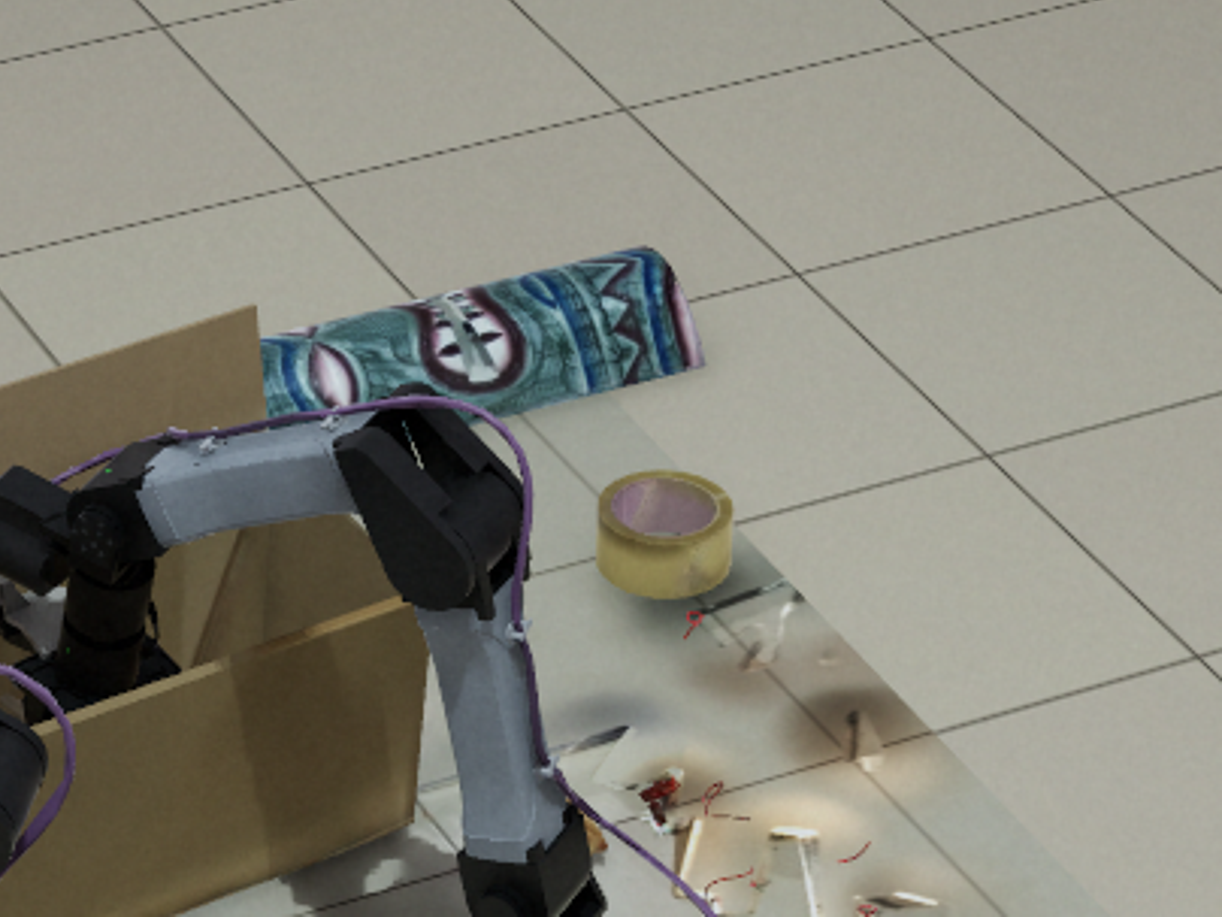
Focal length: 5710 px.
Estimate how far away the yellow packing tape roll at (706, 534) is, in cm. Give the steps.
Physical size: about 10.1 cm
Edges: (596, 534), (731, 534)
Size in the image = 731 - 596 = 135 px
Distance = focal length * physical size / size in the image = 5710 * 10.1 / 135 = 427.2 cm
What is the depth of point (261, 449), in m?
3.708
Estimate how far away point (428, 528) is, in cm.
362.7
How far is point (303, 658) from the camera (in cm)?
388.0
